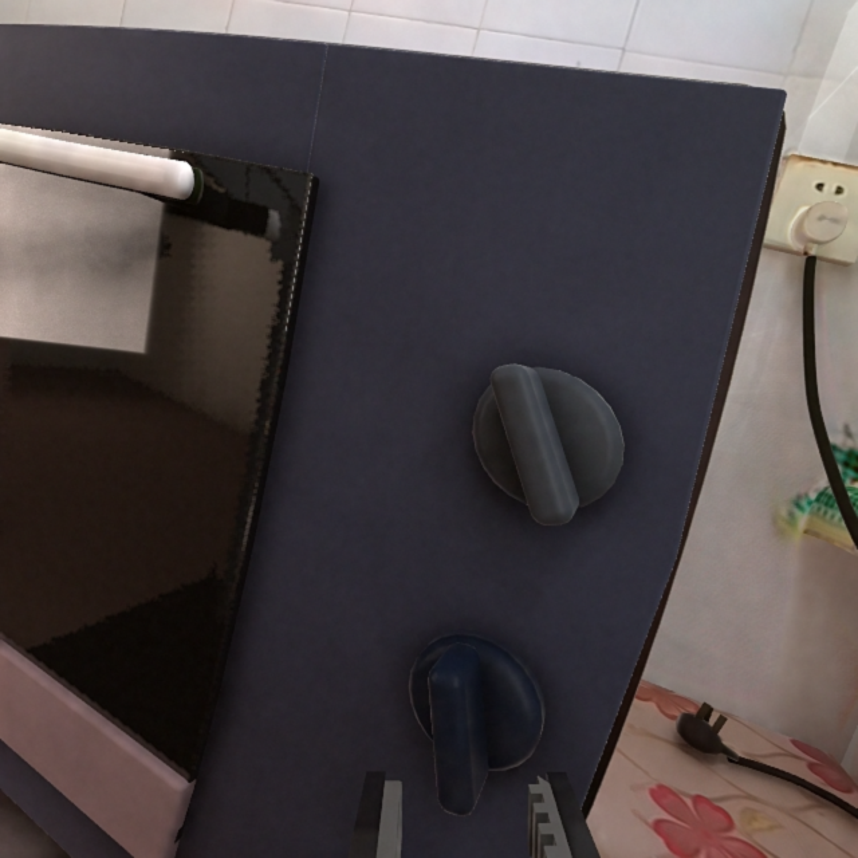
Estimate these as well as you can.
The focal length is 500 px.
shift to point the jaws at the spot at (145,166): 8.1 centimetres left / 13.4 centimetres up
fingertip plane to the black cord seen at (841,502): 26.8 centimetres
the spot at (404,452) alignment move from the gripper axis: 1.3 centimetres left / 6.0 centimetres up
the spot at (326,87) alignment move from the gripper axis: 3.5 centimetres left / 15.9 centimetres up
